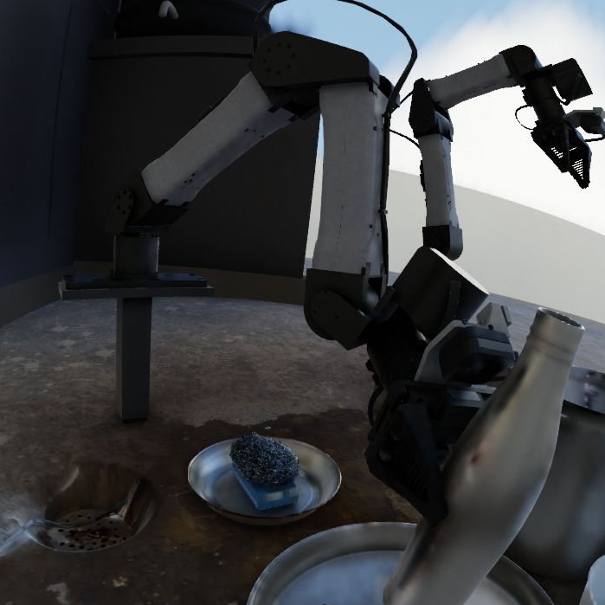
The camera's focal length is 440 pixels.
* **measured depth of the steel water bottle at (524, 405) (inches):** 9
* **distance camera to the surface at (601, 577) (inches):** 12
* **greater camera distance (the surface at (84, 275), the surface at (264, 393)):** surface at (264, 393)
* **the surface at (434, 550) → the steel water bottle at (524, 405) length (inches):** 4
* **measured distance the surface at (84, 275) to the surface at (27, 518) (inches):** 13
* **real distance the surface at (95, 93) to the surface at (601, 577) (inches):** 68
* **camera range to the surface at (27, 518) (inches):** 15
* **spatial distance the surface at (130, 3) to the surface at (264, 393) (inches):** 58
